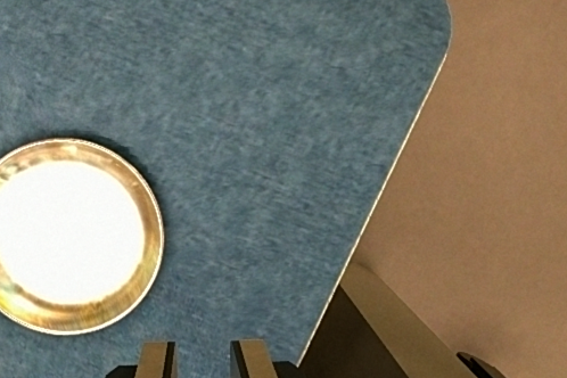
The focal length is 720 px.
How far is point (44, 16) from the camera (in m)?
0.49
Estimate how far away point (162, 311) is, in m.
0.52
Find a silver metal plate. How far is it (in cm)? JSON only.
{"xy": [31, 260], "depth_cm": 51.6}
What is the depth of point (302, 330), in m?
0.53
